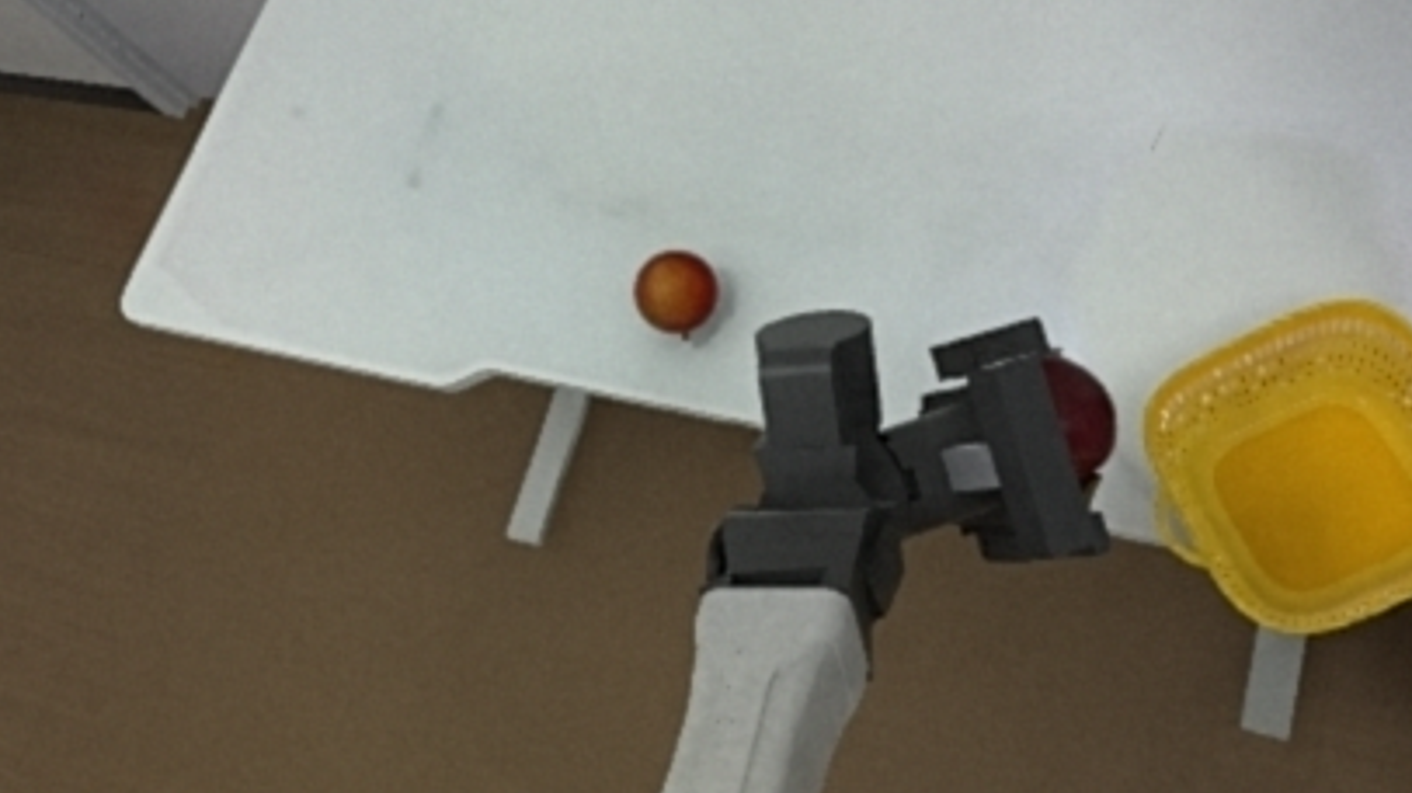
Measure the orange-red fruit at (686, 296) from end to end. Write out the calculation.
Actual size ≈ 7.3 cm
Endpoints: (636, 272), (715, 311)
Size in pixels = √((715 − 636)² + (311 − 272)²) = 88 px
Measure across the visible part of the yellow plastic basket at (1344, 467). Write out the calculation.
Actual size ≈ 19.9 cm
Endpoints: (1264, 323), (1393, 604)
Size in pixels = √((1393 − 1264)² + (604 − 323)²) = 309 px
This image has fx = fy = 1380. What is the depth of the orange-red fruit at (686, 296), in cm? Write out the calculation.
Depth = focal length × actual size / size in pixels = 1380 × 7.3 / 88 = 114.5 cm
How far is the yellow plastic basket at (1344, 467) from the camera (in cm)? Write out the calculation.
Depth = focal length × actual size / size in pixels = 1380 × 19.9 / 309 = 88.9 cm
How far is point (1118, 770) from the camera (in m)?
1.653
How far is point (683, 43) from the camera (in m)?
1.303
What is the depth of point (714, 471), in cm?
197.6
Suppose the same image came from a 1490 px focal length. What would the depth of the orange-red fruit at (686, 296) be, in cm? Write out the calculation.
Depth = focal length × actual size / size in pixels = 1490 × 7.3 / 88 = 123.6 cm
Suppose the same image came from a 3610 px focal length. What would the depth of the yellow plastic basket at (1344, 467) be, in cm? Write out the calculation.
Depth = focal length × actual size / size in pixels = 3610 × 19.9 / 309 = 232.5 cm
